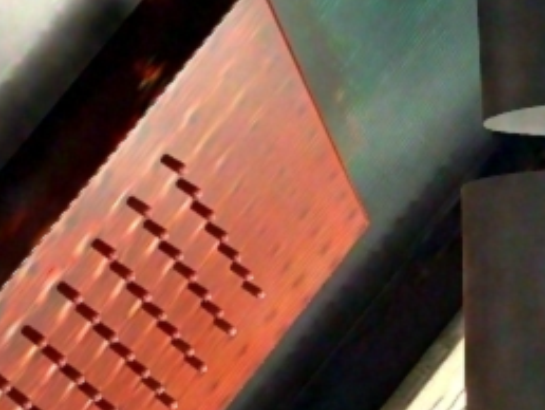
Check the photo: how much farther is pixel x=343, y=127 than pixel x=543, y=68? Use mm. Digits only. 188
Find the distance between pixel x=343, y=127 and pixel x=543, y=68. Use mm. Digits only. 188
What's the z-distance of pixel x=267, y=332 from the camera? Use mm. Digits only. 255
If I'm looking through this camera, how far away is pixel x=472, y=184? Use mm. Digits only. 87
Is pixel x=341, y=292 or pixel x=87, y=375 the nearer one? pixel x=87, y=375
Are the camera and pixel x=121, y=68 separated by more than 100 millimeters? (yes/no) yes
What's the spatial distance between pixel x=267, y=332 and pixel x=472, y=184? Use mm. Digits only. 170
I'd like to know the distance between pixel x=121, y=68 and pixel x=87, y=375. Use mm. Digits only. 46
